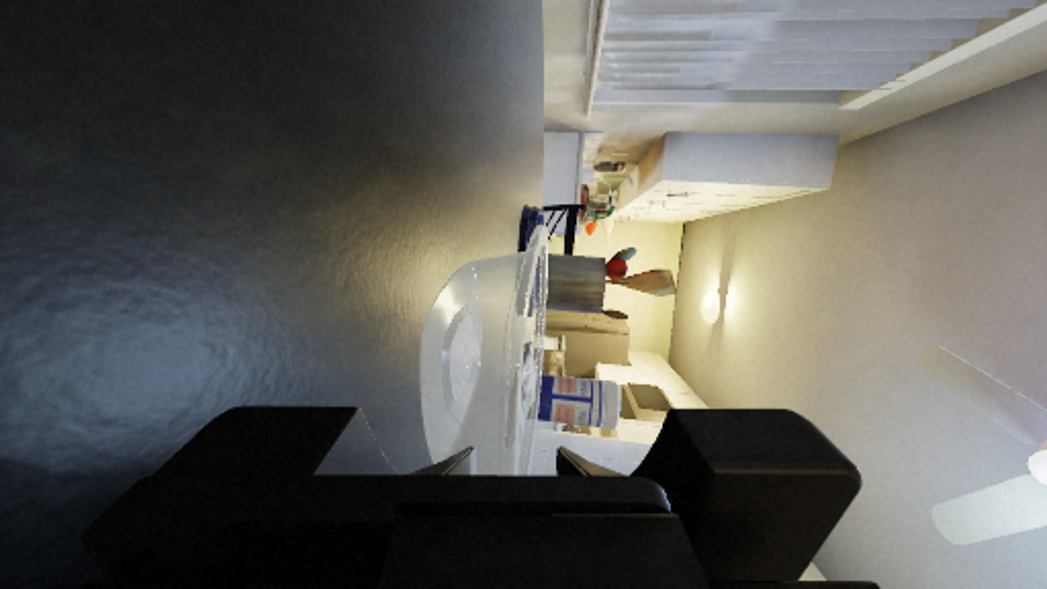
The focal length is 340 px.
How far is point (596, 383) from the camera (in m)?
0.753
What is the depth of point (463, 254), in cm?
23.2
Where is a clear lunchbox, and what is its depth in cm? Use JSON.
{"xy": [467, 395], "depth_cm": 16.1}
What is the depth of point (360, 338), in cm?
12.0
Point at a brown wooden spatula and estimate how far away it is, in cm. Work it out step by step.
Position in the image: (645, 283)
Edge pixels: (605, 282), (674, 282)
Apparent span = 674 - 605 = 69 px
Physical span: about 13.7 cm
Depth = focal length * physical span / apparent span = 340 * 13.7 / 69 = 67.5 cm
